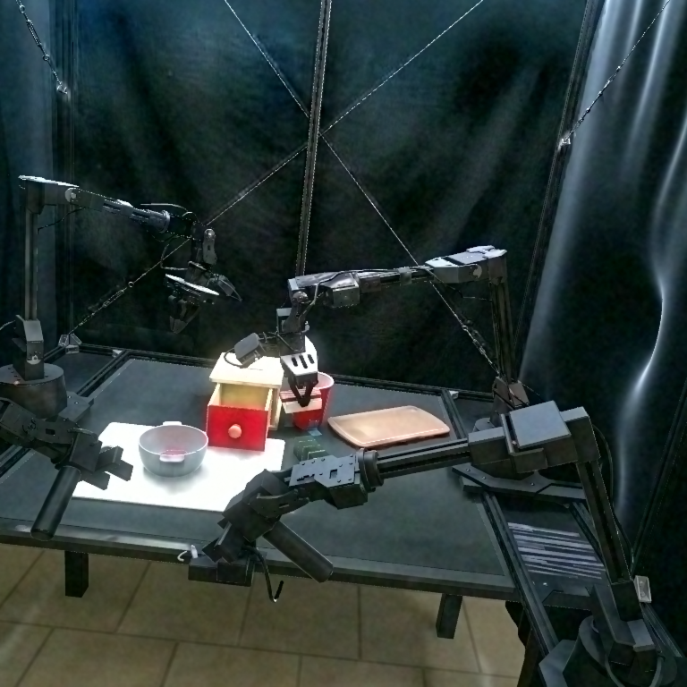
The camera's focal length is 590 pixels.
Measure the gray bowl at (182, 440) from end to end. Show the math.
True size ~ 11.4 cm
Opposite edges: (138, 449), (206, 449)
Size in the image = 206 - 138 = 68 px
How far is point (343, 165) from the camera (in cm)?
144.3
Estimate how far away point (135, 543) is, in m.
0.87
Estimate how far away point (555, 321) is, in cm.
134.7
